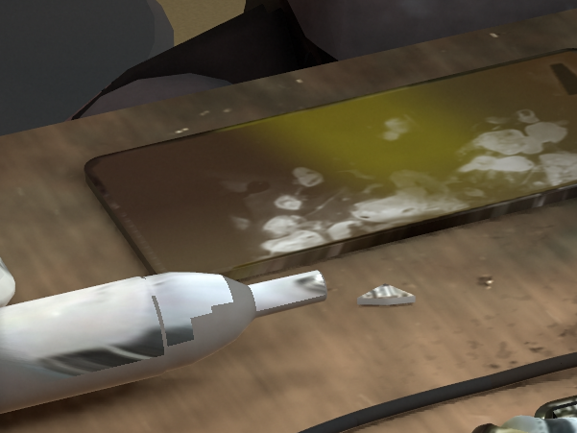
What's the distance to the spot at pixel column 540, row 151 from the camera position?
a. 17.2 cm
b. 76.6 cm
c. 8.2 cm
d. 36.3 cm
b
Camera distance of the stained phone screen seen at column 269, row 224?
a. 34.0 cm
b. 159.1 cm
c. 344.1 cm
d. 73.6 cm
d
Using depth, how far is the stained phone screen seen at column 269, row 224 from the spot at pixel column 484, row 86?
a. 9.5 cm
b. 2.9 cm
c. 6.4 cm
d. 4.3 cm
a
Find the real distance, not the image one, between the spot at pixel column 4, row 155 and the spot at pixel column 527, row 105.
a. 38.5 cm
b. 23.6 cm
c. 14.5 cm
c
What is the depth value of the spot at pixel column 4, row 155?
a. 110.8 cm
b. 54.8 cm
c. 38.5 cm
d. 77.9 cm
d
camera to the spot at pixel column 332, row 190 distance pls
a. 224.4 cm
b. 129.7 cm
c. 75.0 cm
c
